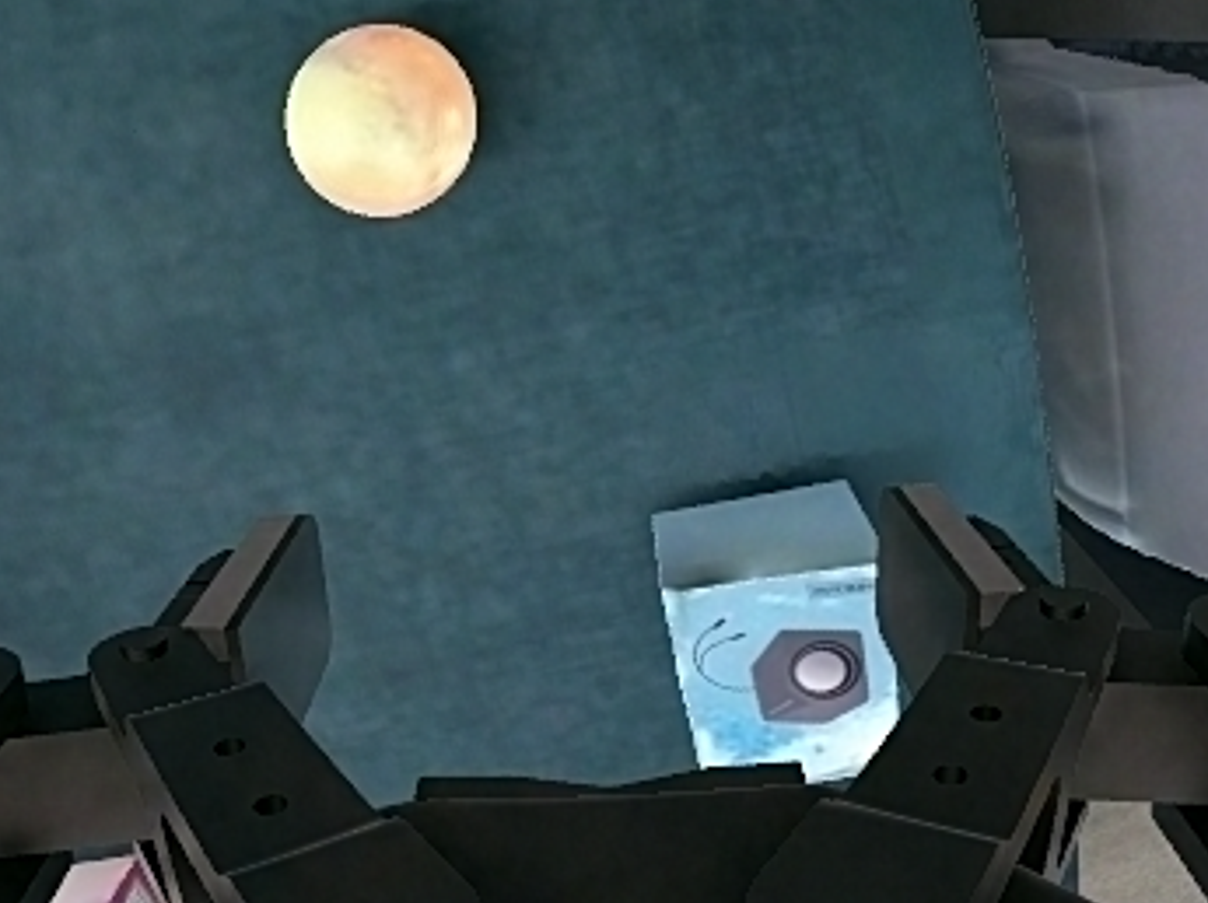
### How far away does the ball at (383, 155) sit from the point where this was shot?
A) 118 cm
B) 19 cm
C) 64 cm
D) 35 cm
D)

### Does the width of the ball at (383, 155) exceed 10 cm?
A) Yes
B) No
B)

